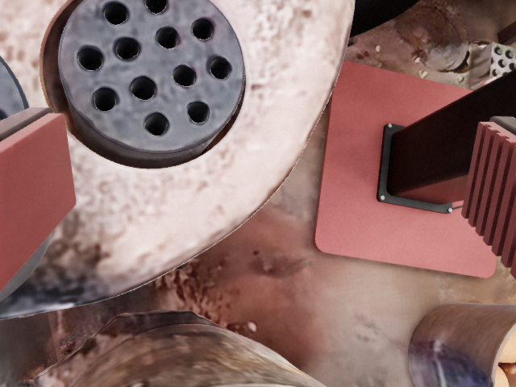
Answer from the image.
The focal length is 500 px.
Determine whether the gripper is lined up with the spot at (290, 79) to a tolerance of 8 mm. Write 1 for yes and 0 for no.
0
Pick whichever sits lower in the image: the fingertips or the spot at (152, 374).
The spot at (152, 374) is lower in the image.
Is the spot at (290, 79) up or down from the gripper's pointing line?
To aim directly at the spot at (290, 79), the end effector must shift, in its own frame, down.
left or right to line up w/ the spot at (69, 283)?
In this image, the spot at (69, 283) sits on the gripper's left.
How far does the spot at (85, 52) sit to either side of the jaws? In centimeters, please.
The lateral shift required before the jaws line up with the spot at (85, 52) is 9.8 cm to the left.
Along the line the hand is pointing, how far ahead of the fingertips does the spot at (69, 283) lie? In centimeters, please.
Counting only the direction the gripper points, the spot at (69, 283) is ahead of the jaw tips by 8.1 cm.
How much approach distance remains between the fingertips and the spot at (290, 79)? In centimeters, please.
The fingertips would come level with the spot at (290, 79) after a forward move of 17.3 cm.
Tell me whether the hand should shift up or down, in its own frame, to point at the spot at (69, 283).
To aim directly at the spot at (69, 283), the end effector must shift, in its own frame, down.
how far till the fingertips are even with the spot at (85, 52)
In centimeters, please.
Projected onto the approach axis, the distance from the fingertips to the spot at (85, 52) comes to 15.8 cm.
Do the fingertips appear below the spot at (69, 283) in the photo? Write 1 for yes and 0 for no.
0.
